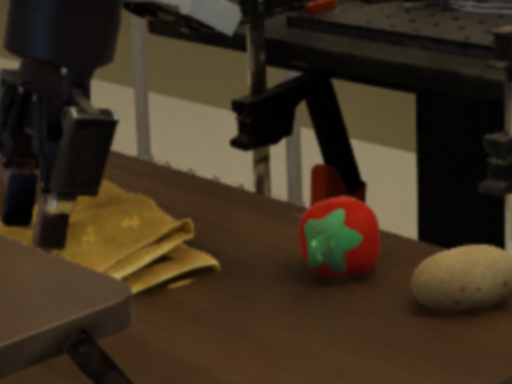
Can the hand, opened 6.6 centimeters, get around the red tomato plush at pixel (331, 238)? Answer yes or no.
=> Yes
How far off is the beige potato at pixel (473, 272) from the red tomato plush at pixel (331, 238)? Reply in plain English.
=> Just about 9.6 centimeters.
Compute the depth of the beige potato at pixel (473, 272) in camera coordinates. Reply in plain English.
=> Close to 109.4 centimeters.
